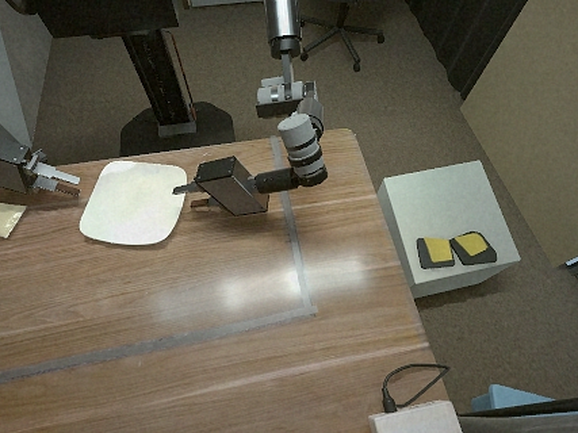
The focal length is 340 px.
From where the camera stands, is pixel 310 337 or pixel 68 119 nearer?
pixel 310 337

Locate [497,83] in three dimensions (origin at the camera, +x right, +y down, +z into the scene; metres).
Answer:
(1.122, -0.718, 1.826)

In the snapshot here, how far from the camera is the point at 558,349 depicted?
4.912 feet

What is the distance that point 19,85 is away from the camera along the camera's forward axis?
6.305ft

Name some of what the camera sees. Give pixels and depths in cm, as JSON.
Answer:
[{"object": "white plate", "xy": [117, 209], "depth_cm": 77.9}, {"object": "white power outlet box", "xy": [393, 420], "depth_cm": 56.3}]

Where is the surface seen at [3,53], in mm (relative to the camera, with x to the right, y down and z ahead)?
(-1534, -877, 1829)

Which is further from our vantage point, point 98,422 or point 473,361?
point 473,361

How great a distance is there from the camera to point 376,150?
1990 mm

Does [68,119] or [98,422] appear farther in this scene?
[68,119]

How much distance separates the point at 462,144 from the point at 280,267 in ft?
5.766

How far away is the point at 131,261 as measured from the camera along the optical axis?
2.390 ft

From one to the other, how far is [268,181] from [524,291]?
1.577m

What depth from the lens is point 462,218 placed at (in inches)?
56.29

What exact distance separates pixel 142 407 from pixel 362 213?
58.7 centimetres

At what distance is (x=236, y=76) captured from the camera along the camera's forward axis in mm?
2251

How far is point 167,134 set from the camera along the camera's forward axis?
157.5 centimetres

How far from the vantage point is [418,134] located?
205.5 centimetres

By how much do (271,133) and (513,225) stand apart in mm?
1417
